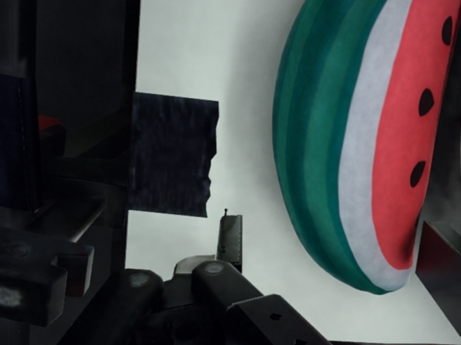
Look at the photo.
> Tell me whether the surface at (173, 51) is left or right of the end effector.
Left.
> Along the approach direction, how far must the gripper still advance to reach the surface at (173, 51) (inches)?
Close to 1.2 in.
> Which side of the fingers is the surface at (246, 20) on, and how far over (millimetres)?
That's 30 mm to the left.
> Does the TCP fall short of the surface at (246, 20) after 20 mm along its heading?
Yes
